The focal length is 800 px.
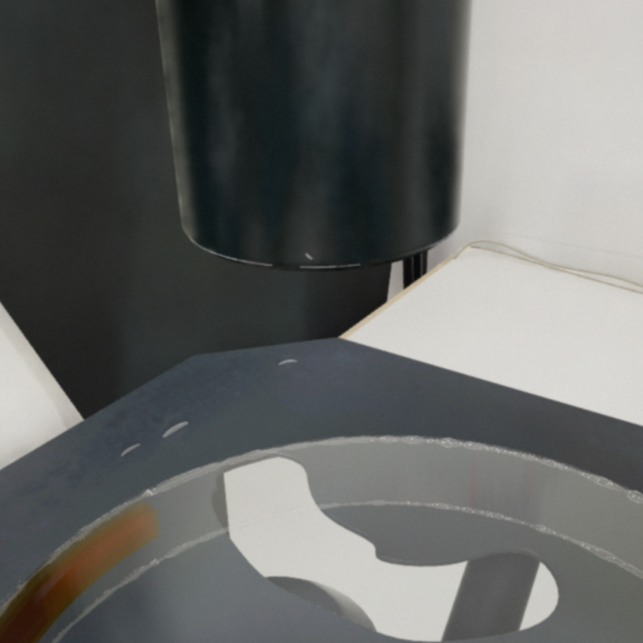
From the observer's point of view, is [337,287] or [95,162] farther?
[337,287]

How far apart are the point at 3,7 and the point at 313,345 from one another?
1.065 feet

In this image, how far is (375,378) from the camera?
233mm

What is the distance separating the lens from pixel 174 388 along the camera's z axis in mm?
231

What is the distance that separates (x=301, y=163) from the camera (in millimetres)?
105

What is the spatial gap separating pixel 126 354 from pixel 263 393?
0.392 m

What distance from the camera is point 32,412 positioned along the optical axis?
0.758ft

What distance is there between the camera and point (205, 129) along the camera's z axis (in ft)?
0.358

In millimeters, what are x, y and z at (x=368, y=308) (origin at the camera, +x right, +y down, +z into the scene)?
(48, -13, 819)

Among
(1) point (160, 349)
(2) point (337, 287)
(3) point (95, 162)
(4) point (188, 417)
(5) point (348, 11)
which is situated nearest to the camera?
(5) point (348, 11)

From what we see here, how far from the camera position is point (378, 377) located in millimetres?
234

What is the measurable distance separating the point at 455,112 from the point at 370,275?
27.38 inches

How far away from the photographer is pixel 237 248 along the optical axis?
11.4 cm

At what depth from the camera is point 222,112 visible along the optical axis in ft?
0.348

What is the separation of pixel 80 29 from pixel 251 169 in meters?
0.444

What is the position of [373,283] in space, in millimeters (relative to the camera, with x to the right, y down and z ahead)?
(52, -38, 815)

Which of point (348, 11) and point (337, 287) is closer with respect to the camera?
point (348, 11)

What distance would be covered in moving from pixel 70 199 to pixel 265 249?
1.459 ft

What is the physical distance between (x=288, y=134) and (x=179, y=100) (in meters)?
0.018

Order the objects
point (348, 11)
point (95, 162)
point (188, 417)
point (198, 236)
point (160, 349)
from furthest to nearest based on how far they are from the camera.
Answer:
point (160, 349) → point (95, 162) → point (188, 417) → point (198, 236) → point (348, 11)

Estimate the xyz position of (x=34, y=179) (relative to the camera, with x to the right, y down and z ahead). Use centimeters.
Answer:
(-17.6, -8.7, 49.9)

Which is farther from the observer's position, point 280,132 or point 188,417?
point 188,417

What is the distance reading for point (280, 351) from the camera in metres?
0.250
